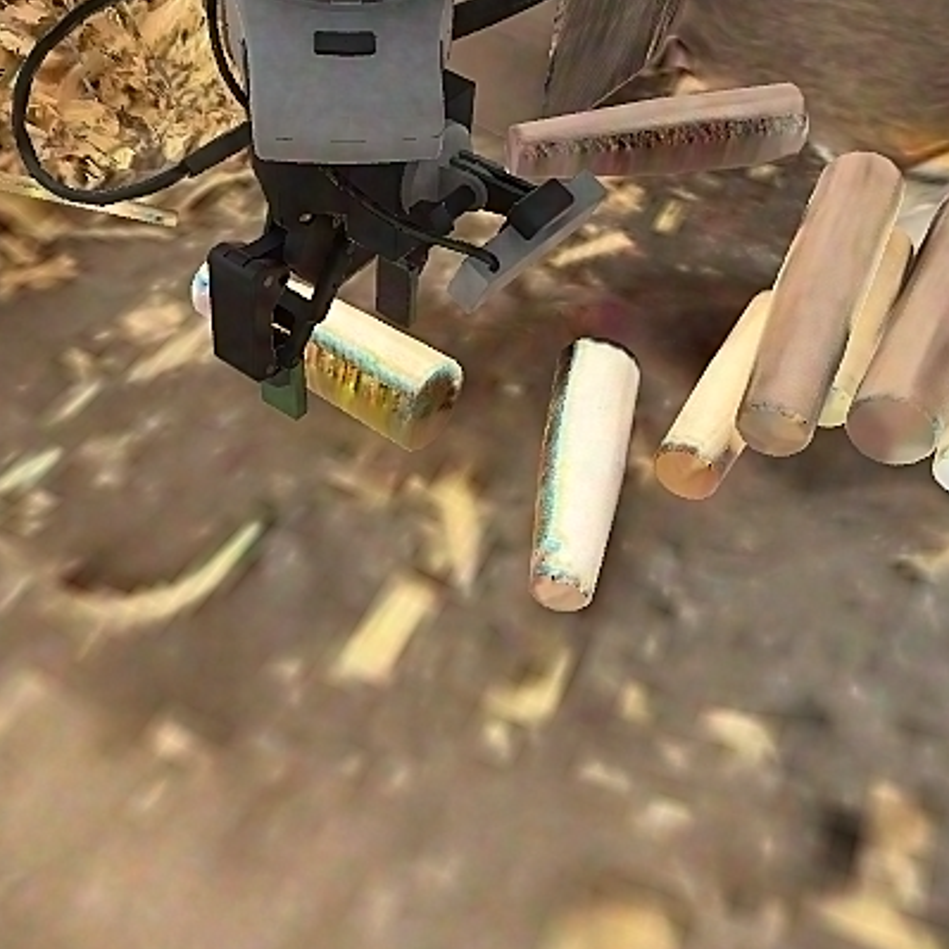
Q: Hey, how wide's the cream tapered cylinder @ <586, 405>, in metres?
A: 0.039
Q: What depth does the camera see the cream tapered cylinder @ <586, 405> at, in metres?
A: 0.479
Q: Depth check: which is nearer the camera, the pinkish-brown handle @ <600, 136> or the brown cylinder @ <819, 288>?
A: brown cylinder
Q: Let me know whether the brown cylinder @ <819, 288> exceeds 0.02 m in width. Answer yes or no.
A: yes
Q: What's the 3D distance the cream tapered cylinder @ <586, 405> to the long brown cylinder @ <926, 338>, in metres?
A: 0.174
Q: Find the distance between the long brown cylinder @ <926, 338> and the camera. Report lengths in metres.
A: 0.492
